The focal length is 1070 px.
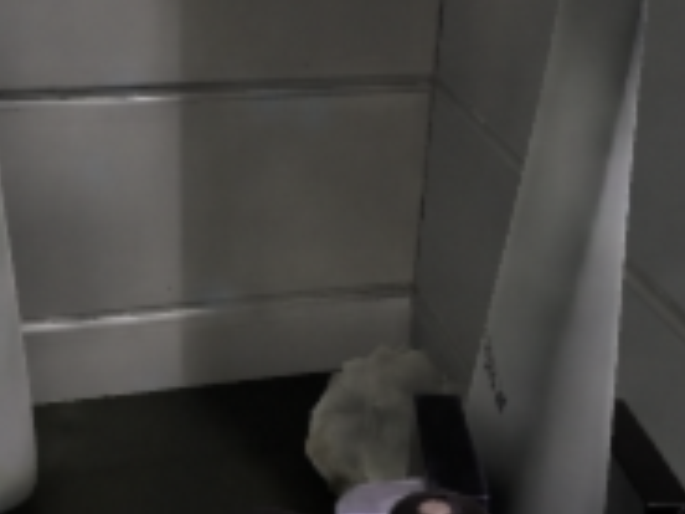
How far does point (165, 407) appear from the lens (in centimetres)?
35.7

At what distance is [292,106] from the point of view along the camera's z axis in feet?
1.085

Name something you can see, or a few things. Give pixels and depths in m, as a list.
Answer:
- thin white tube (545, 422): 0.127 m

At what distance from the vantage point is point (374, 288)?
37.1 centimetres

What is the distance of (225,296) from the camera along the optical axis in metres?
0.355

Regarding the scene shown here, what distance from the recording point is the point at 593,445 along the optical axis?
0.129 meters

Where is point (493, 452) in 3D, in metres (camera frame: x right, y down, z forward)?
(0.020, 0.026, 0.138)

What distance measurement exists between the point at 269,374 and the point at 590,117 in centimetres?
27.1

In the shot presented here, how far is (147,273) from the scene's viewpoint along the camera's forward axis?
34.4 centimetres

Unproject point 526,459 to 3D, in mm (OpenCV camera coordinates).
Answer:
(23, 25, 131)

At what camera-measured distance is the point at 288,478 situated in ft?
1.072

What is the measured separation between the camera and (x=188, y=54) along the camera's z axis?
315 mm
